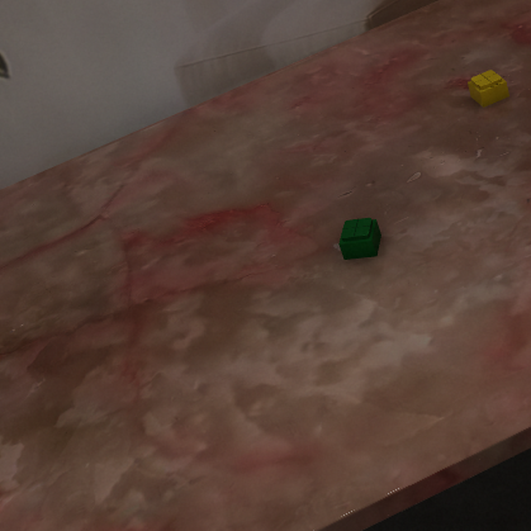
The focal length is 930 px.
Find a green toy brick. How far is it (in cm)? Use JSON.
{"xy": [352, 241], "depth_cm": 85.7}
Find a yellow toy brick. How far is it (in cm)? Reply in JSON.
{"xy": [491, 84], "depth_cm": 100.9}
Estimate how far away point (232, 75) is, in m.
1.268
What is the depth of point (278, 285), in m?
0.869
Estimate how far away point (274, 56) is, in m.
1.272
